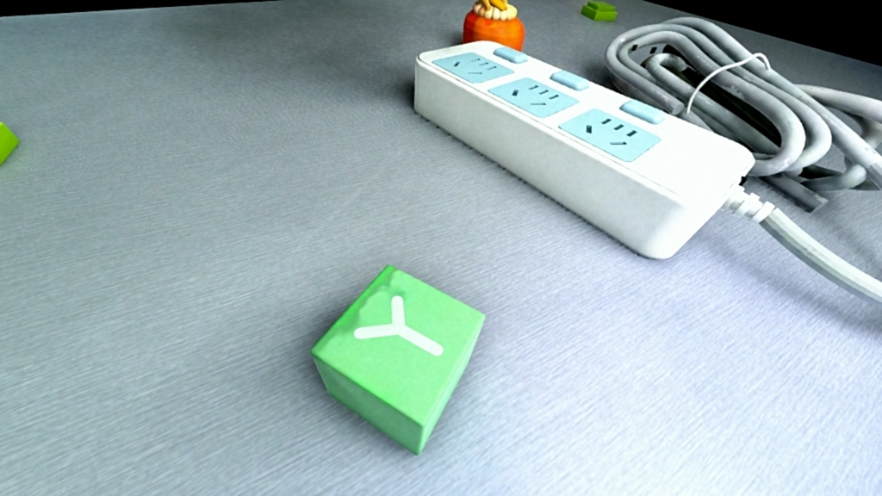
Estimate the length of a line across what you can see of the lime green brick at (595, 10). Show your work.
Actual size ≈ 4.4 cm
Edges: (581, 9), (617, 12)
Apparent size = √((617 − 581)² + (12 − 9)²) = 36 px
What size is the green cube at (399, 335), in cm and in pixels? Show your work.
Actual size ≈ 3.7 cm
Edges: (358, 415), (427, 284)
Apparent size = √((427 − 358)² + (415 − 284)²) = 148 px
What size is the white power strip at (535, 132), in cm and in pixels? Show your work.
Actual size ≈ 15.6 cm
Edges: (415, 81), (716, 210)
Apparent size = √((716 − 415)² + (210 − 81)²) = 327 px
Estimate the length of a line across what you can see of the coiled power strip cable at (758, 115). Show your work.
Actual size ≈ 17.4 cm
Edges: (608, 46), (869, 167)
Apparent size = √((869 − 608)² + (167 − 46)²) = 288 px
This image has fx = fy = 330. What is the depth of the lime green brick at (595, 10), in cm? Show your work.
Depth = focal length × actual size / apparent size = 330 × 4.4 / 36 = 40.3 cm
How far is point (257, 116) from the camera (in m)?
0.186
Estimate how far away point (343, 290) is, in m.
0.114
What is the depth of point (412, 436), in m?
0.072
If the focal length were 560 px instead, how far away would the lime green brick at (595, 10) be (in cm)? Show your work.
Depth = focal length × actual size / apparent size = 560 × 4.4 / 36 = 68.4 cm
